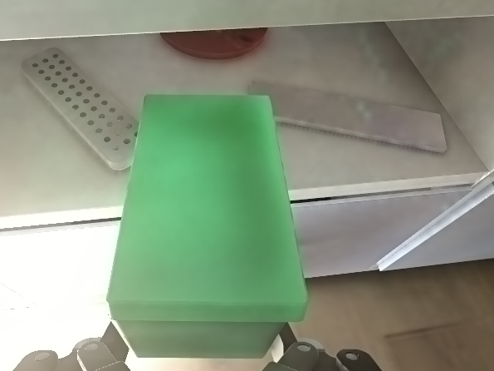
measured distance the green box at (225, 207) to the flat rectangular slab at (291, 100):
244 millimetres
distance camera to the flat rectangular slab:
371 millimetres
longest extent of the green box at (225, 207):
153 millimetres
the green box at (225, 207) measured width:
81 millimetres
